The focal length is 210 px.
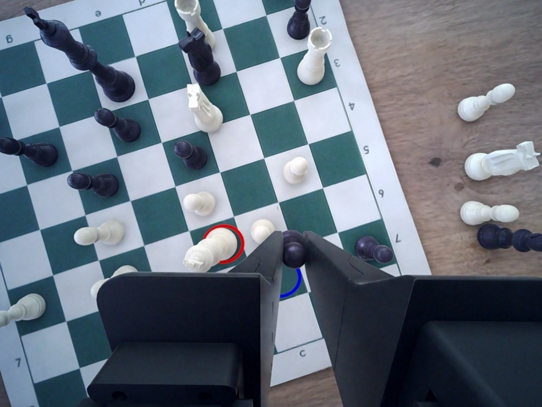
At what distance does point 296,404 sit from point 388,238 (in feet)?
0.507

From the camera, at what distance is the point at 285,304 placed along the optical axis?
0.171m

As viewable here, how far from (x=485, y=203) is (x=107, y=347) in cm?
33.5

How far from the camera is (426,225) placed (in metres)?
0.177

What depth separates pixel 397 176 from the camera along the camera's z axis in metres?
0.178

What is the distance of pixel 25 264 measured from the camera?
17.1 centimetres

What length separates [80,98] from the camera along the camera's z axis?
6.94 inches

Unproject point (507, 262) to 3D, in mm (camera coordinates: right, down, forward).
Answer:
(199, 49, 176)

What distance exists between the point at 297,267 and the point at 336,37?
0.194m

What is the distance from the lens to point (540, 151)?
7.07 inches

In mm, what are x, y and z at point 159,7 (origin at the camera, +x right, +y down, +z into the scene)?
(-95, -167, 179)

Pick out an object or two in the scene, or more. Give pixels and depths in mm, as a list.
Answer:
- white pawn (101, 234): 157 mm
- black pawn (96, 183): 158 mm
- white chess king (200, 259): 114 mm

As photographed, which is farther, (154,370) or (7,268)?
(7,268)

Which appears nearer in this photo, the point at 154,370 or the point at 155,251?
the point at 154,370

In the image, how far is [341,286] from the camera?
0.204 feet

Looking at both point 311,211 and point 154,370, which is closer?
point 154,370

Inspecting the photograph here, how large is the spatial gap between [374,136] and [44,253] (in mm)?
288

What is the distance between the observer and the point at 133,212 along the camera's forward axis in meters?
0.173
